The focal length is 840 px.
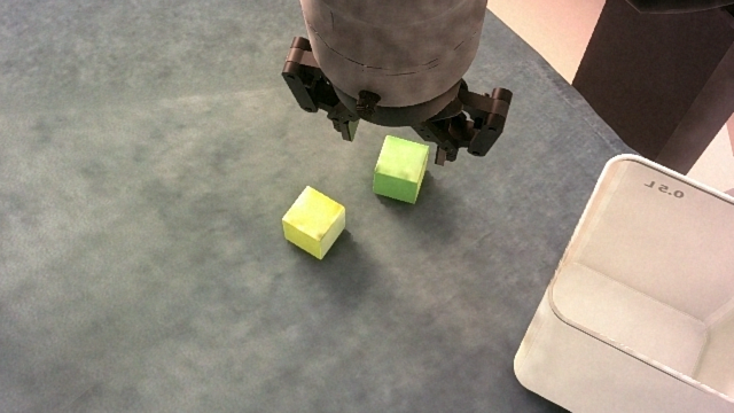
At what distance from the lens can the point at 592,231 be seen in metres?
0.598

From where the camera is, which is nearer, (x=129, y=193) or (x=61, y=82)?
(x=129, y=193)

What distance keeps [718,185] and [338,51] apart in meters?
1.081

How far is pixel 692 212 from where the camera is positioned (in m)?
0.528

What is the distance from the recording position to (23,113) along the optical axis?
705mm

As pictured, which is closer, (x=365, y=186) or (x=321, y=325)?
(x=321, y=325)

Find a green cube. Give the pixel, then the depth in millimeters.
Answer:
(398, 153), 655 millimeters

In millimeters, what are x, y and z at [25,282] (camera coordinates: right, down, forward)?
(-258, 58, 639)

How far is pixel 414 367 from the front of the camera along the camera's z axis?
61.6 centimetres

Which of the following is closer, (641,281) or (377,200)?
(641,281)

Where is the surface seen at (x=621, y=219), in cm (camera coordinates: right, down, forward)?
(17.2, 0.9, 57.2)

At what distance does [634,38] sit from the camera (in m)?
0.885

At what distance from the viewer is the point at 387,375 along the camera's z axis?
2.010 feet

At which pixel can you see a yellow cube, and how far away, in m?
(315, 223), 0.627 m

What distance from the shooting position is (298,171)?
68.6 centimetres

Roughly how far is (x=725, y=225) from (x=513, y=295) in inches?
6.80

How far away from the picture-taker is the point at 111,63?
72.9cm

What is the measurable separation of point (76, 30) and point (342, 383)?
394 mm

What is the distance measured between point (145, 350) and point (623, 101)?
611 millimetres
